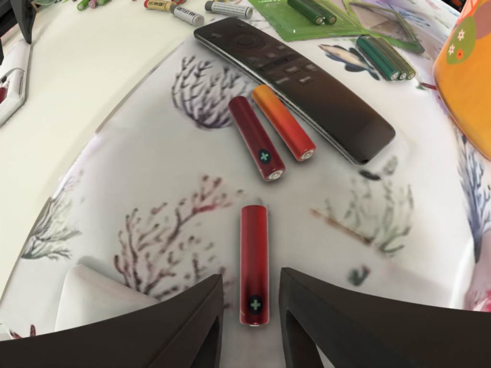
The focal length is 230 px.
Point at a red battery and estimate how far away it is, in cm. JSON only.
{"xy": [251, 213], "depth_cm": 8.2}
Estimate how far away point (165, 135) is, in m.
0.109
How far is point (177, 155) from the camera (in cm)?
10.5
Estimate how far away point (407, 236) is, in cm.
8.8
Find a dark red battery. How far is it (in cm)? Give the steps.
Location: (242, 117)
Endpoints: (245, 142), (266, 132)
Size in the image = sqrt((266 - 245)**2 + (142 - 132)**2) = 23 px
True size ~ 1.0 cm
Distance from the camera = focal length * true size / size in the image = 230 * 1.0 / 23 = 10.0 cm
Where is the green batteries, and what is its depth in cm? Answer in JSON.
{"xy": [398, 71], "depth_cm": 11.9}
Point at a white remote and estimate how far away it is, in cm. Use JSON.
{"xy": [19, 54], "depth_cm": 14.7}
